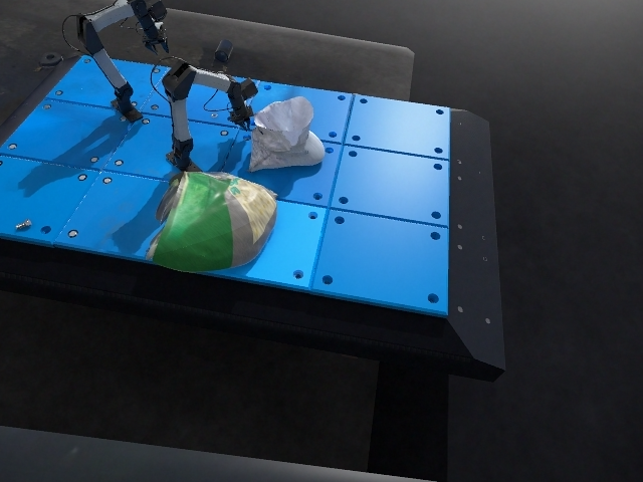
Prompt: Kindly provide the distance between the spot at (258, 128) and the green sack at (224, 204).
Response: Going straight from the spot at (258, 128) to the green sack at (224, 204) covers 0.51 m.

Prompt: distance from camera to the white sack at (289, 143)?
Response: The camera sees the white sack at (289, 143) at a depth of 1.89 m.

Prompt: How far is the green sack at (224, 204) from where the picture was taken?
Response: The depth at the green sack at (224, 204) is 1.59 m.

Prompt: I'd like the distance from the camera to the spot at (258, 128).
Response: The camera sees the spot at (258, 128) at a depth of 1.94 m.

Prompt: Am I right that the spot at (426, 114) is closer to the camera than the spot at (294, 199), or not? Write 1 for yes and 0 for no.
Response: 0

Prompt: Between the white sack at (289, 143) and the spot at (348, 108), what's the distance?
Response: distance from the white sack at (289, 143) to the spot at (348, 108) is roughly 0.50 m

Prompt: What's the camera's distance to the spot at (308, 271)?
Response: The camera sees the spot at (308, 271) at a depth of 1.66 m.

